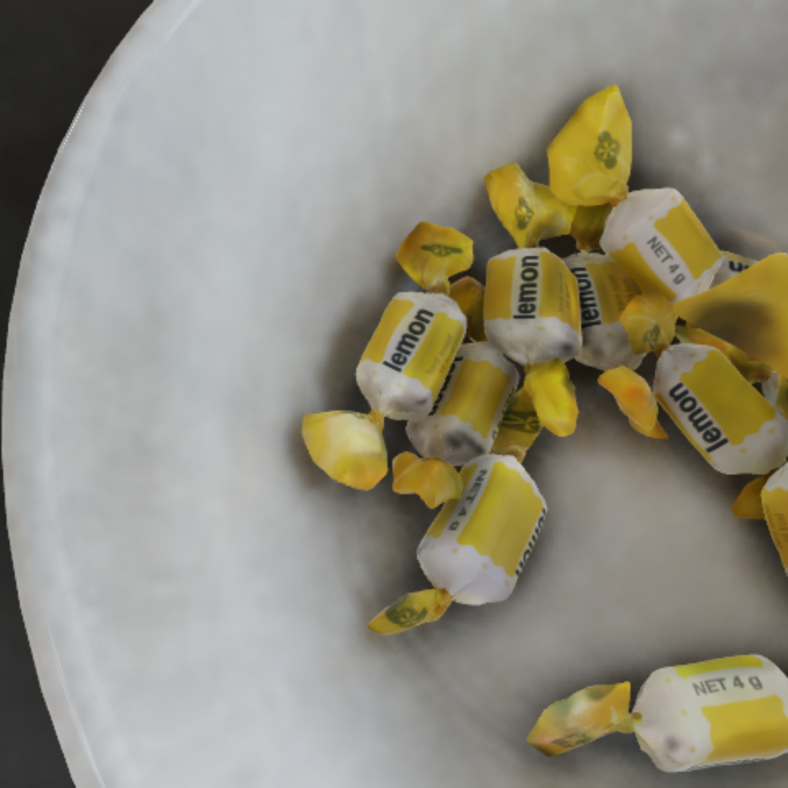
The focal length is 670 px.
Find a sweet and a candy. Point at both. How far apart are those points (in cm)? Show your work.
Sweet: at (685, 389), depth ≈ 12.0 cm
Candy: at (769, 711), depth ≈ 9.6 cm
Difference in the image plane ≈ 4.6 cm
Depth difference = 12.0 - 9.6 = 2.4 cm
Distance = √(difference in the image plane² + depth difference²) = √(4.6² + 2.4²) = 5.2 cm
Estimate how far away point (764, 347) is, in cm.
5.4
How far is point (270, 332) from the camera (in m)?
0.103
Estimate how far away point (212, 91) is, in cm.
8.0
